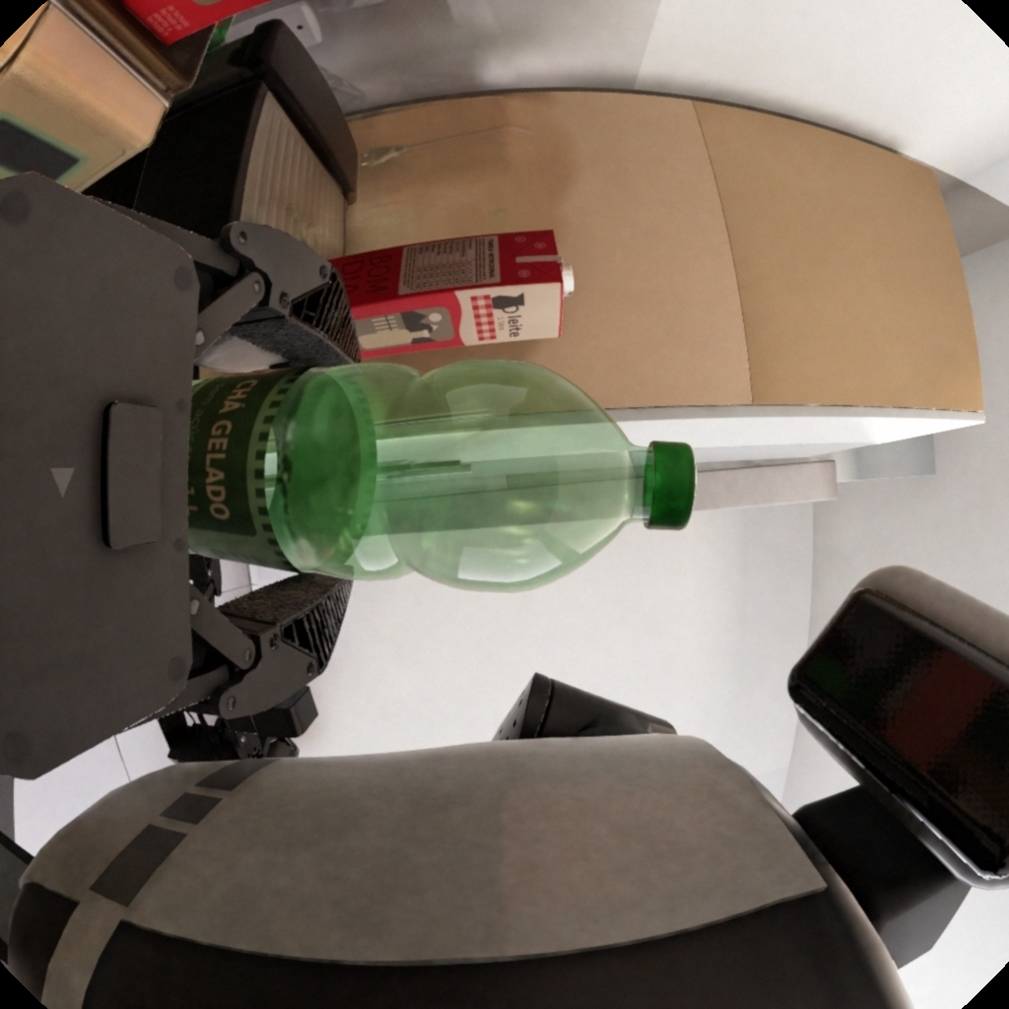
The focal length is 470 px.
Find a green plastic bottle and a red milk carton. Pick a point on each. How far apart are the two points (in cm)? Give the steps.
Green plastic bottle: at (453, 516), depth ≈ 12.5 cm
Red milk carton: at (507, 292), depth ≈ 33.1 cm
Gap in the image plane ≈ 16.5 cm
Depth gap = 33.1 - 12.5 = 20.6 cm
Distance = √(gap in the image plane² + depth gap²) = √(16.5² + 20.6²) = 26.4 cm
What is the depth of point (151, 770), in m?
1.051
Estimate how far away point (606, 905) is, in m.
0.094
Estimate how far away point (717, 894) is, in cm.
9.2
